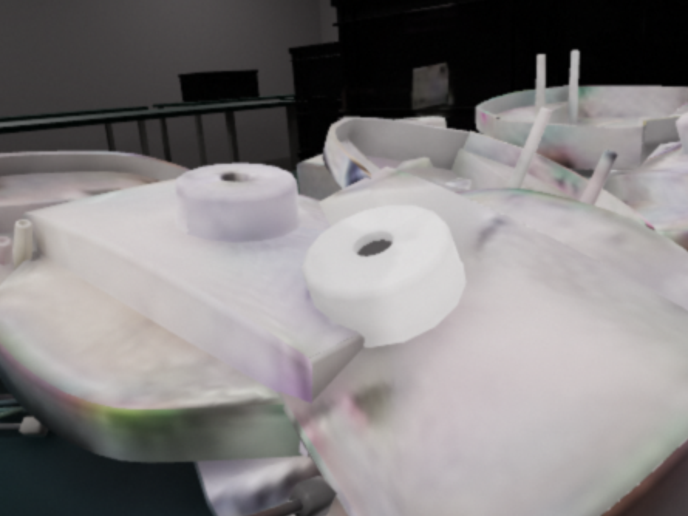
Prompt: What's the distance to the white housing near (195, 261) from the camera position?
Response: Approx. 12.1 cm

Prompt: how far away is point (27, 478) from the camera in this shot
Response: Approx. 12.6 cm

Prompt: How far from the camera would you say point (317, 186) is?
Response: Approx. 26.3 cm

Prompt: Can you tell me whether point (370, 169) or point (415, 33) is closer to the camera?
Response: Point (370, 169)

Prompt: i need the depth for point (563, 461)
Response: Approx. 7.7 cm

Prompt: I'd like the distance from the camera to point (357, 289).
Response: Approx. 9.8 cm

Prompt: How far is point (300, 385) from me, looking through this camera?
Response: Approx. 9.8 cm

